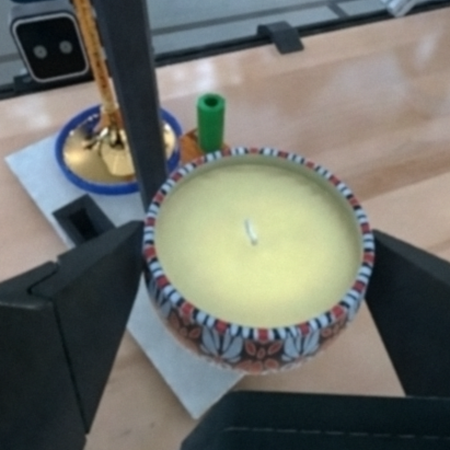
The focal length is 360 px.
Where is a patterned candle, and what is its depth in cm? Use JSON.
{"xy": [251, 231], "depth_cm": 9.7}
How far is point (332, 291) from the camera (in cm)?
8.8
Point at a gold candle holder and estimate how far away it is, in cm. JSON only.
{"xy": [111, 165], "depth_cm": 20.1}
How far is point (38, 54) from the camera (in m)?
0.258
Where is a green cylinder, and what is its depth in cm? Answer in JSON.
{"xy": [214, 116], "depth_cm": 16.3}
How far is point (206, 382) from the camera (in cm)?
14.5
